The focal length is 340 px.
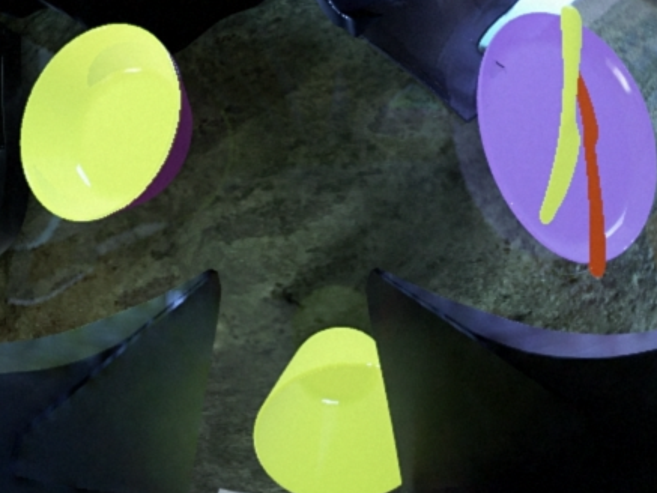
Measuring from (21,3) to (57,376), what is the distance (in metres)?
0.401

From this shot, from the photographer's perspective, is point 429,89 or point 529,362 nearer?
point 529,362

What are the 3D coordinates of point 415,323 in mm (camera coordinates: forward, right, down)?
(76, 20, 18)

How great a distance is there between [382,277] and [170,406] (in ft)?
0.218

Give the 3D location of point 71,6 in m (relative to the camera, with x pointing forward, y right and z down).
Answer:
(0.181, -0.219, -0.208)

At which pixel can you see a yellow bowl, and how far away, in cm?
(99,140), 19.1 cm

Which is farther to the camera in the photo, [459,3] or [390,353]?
[459,3]

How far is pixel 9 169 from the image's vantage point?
0.579 feet

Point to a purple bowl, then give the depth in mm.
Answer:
(164, 167), 158 mm

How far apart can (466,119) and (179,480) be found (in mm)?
233

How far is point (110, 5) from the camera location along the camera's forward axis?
180 mm

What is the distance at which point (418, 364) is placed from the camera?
0.241 feet

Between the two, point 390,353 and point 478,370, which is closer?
point 478,370

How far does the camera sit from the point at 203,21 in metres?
0.192

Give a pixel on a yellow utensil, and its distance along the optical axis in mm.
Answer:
(570, 160), 197 mm

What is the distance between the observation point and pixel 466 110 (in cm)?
20.2

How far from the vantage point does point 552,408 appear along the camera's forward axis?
3.2 centimetres

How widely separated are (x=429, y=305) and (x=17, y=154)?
0.306 m

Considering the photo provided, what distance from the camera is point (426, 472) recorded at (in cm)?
6.5

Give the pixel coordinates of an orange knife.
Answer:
[590, 114]

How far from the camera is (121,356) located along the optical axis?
4.1cm
